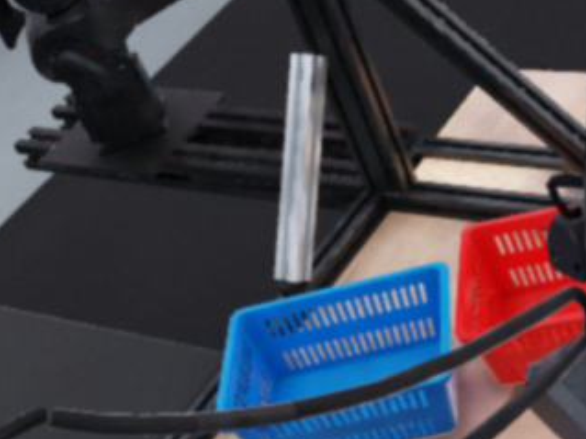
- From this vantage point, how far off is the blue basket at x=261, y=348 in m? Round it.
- about 1.04 m
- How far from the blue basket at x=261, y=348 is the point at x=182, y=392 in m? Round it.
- about 0.07 m
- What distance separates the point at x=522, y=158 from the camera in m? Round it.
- about 1.12 m
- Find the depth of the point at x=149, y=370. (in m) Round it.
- about 1.10 m
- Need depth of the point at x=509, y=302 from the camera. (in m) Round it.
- about 1.02 m
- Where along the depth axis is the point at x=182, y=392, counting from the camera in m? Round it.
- about 1.06 m
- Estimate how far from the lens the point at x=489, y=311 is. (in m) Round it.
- about 0.99 m
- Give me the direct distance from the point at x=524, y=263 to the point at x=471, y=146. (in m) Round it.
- about 0.17 m
